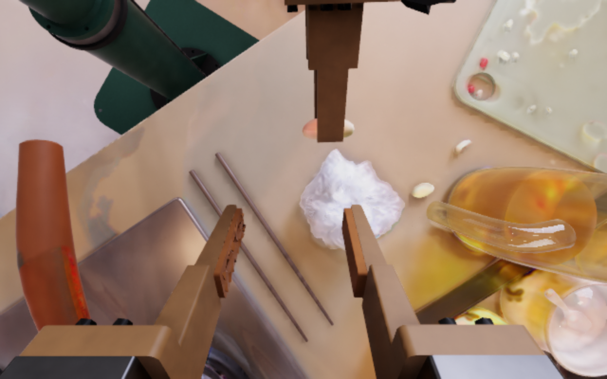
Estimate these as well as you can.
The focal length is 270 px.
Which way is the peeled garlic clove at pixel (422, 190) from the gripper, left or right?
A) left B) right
B
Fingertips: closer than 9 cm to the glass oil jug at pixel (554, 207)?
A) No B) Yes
A
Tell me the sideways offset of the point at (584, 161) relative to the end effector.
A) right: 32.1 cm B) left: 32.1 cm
A
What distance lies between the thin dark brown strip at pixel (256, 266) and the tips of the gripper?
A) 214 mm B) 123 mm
A
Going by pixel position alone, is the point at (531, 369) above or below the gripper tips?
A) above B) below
B
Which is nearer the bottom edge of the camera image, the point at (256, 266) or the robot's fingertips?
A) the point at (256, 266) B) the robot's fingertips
A
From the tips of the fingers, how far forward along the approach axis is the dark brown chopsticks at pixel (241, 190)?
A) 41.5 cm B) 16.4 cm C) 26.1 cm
B
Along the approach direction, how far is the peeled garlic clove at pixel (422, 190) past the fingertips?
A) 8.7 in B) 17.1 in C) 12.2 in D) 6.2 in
D
